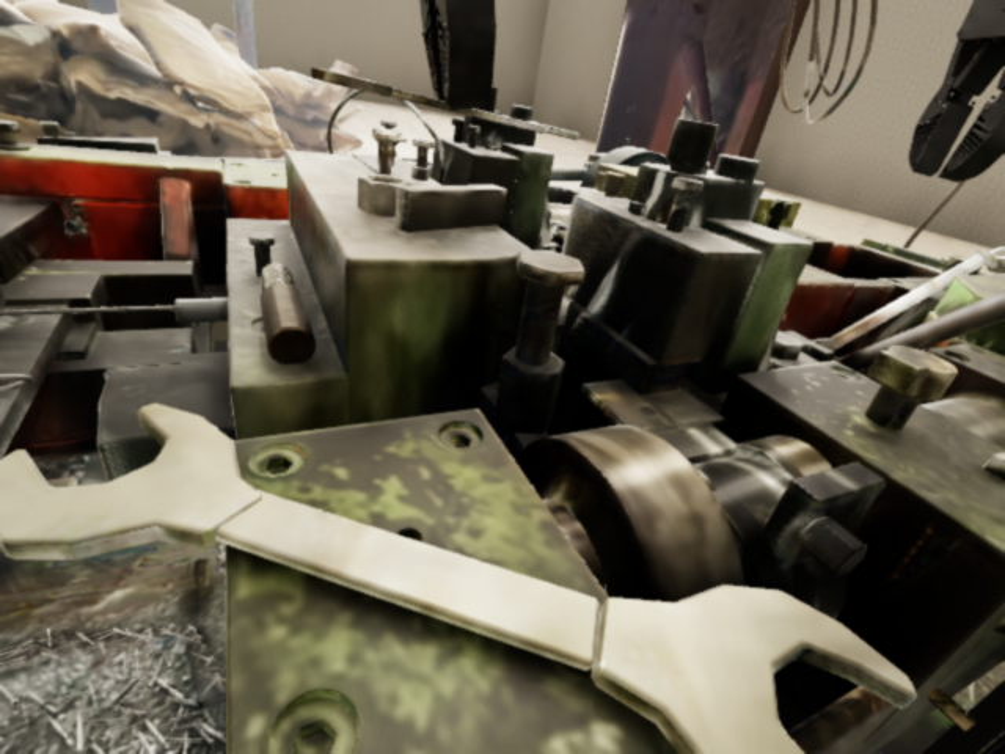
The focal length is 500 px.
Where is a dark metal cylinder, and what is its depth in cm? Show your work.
Pixel: (288, 340)
Opposite edges: (262, 318), (305, 309)
Apparent span = √((305 − 262)² + (318 − 309)²) = 44 px
Physical span ≈ 2.1 cm
Distance = focal length × physical span ÷ apparent span = 500 × 2.1 ÷ 44 = 23.9 cm
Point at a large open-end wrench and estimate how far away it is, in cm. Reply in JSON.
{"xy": [641, 654], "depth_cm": 11.5}
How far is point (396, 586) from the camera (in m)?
0.122
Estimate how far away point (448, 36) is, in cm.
27.1
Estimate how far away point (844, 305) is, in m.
0.497
